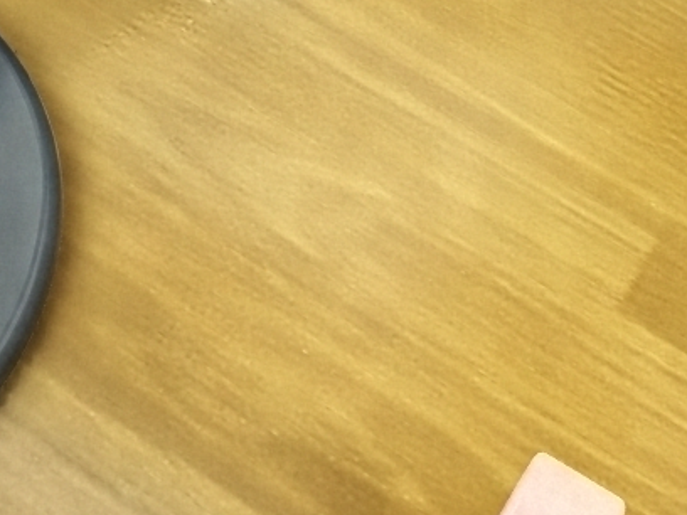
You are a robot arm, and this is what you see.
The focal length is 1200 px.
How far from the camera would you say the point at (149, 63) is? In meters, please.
0.285
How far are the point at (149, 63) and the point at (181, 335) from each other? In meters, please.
0.070
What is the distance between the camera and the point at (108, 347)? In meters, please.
0.257
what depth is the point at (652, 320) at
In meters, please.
0.260
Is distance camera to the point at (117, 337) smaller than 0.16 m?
nope
